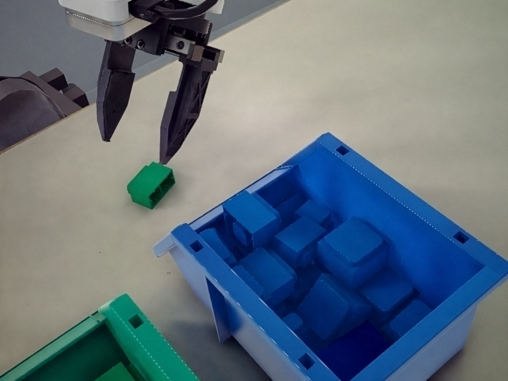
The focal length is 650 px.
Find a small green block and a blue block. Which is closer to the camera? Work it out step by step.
Small green block: at (155, 184), depth ≈ 47.4 cm
Blue block: at (256, 215), depth ≈ 39.2 cm
Compare the depths: 39.2 < 47.4
Closer: blue block
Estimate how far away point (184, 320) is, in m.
0.41
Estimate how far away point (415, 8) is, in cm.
62.6
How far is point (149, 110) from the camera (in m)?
0.56
